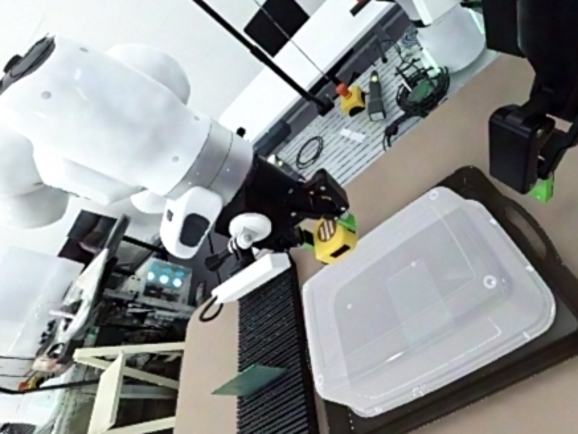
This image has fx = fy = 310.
Measured from the camera, the white translucent box at column 369, row 322 is 40.7 centimeters away.
The distance of the tape measure at column 336, row 244 from the point at column 394, row 52 is about 90.5 centimeters.
Measured from the camera, the tape measure at column 336, row 244 is 40.6 centimeters away.
